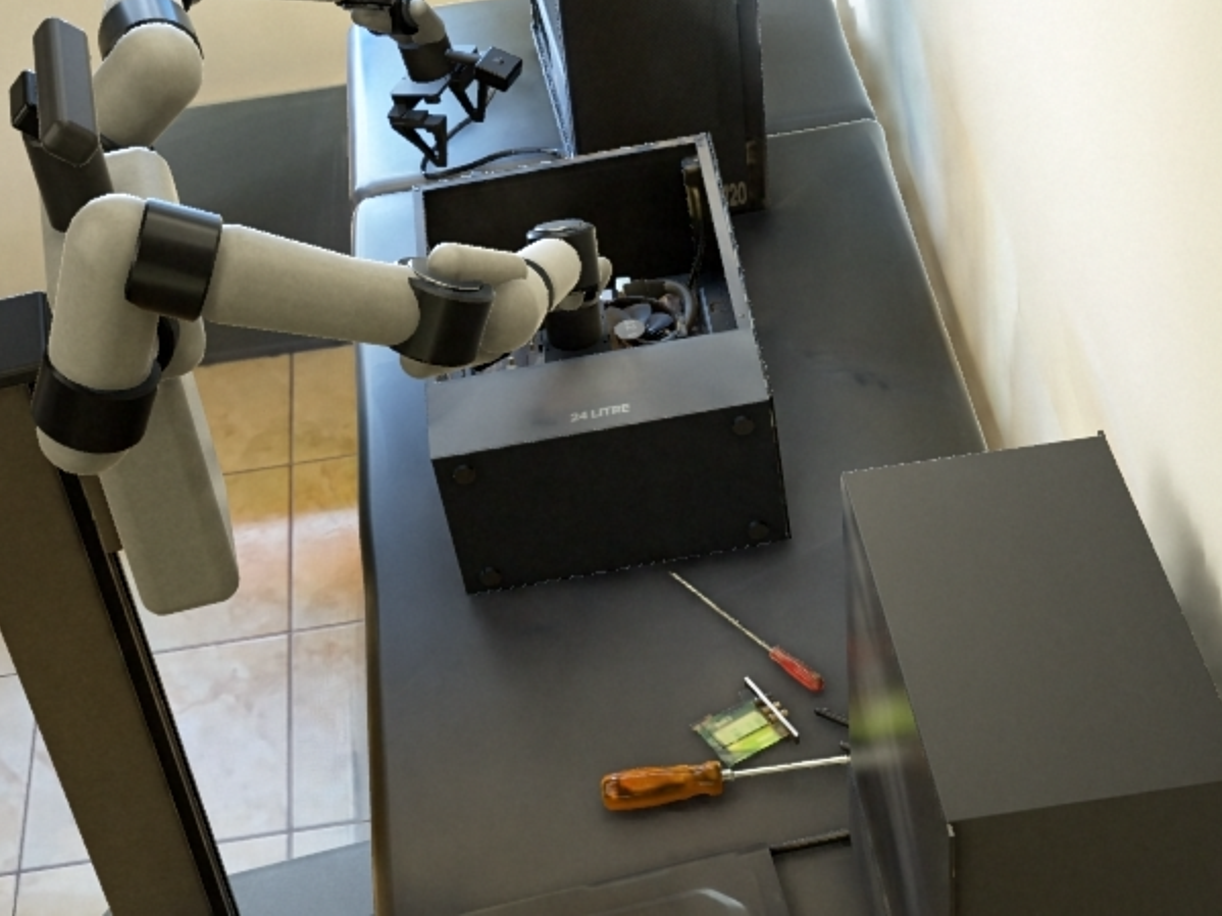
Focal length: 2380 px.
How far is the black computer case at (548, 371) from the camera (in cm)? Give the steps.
True span ≈ 31.8 cm
Edge pixels: (426, 394), (758, 334)
Span in pixels = √((758 - 426)² + (394 - 334)²) = 337 px
Depth = focal length × true span / span in pixels = 2380 × 31.8 / 337 = 224.6 cm
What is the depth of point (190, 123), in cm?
371.9
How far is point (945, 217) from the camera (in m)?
2.590
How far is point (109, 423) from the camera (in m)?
1.913
